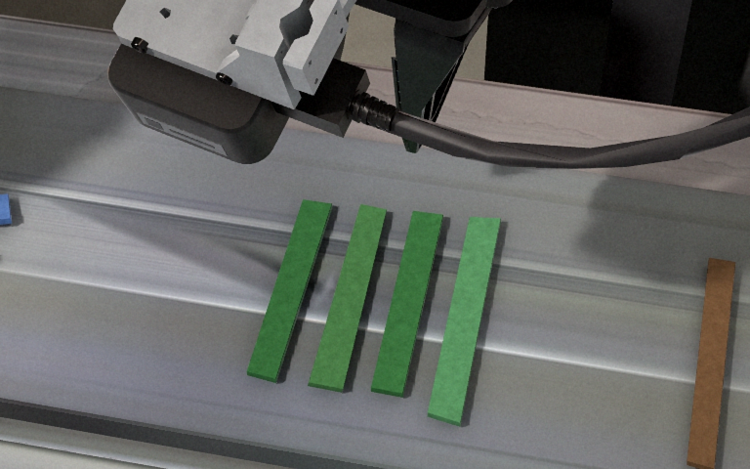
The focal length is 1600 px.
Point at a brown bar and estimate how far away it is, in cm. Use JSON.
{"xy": [704, 420], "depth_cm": 52.5}
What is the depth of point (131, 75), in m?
0.399
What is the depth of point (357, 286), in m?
0.560
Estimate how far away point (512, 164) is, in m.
0.385
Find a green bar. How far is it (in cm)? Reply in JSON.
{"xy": [479, 237], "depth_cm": 57.2}
